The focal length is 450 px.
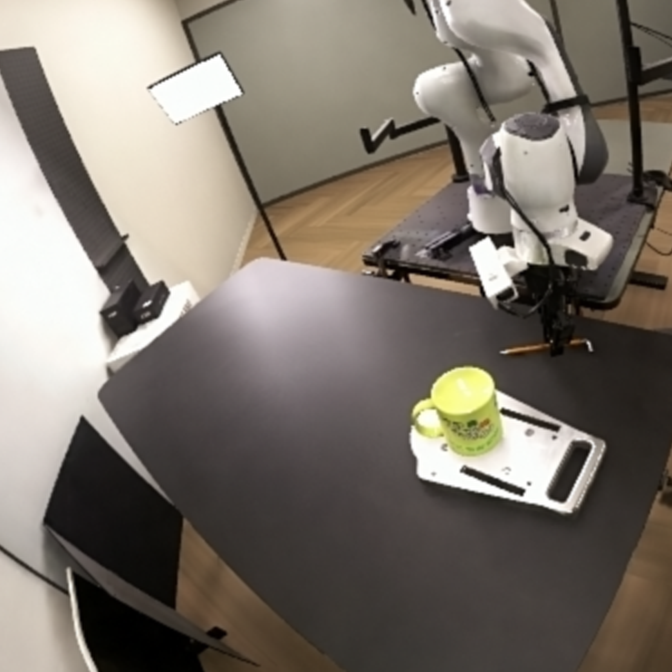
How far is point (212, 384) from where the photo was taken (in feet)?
3.266

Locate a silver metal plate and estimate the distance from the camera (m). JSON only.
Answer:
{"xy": [549, 442], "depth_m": 0.545}

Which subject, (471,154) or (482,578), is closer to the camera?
(482,578)

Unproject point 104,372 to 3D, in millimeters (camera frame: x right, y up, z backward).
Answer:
(-917, -146, -1603)

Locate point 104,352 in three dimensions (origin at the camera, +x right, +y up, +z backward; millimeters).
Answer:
(-936, -72, -1640)

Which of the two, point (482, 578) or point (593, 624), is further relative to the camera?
point (482, 578)

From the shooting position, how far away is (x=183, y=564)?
154.4 centimetres

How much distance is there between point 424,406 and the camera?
0.581 metres

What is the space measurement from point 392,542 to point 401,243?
79.8 centimetres

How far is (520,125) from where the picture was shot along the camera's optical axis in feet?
1.424

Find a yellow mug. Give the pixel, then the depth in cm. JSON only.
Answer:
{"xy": [460, 412], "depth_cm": 53.1}

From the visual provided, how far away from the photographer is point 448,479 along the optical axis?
0.571 m

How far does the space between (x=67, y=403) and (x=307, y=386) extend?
101.0 cm

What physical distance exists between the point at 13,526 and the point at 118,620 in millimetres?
383

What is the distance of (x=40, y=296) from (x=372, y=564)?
1.430m

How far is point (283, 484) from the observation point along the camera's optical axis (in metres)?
0.701

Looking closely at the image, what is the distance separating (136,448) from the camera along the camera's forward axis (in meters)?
0.920

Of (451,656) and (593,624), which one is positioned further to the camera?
(451,656)

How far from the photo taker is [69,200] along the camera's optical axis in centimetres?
161.8
